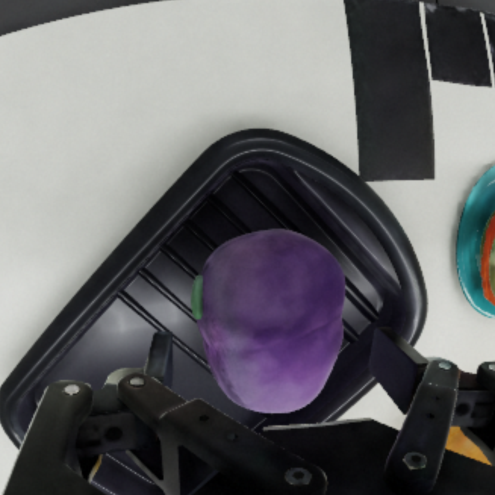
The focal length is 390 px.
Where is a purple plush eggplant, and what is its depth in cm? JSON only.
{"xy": [298, 285], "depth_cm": 14.8}
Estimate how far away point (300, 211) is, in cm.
19.9
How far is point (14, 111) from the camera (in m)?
0.181
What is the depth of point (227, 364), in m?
0.155
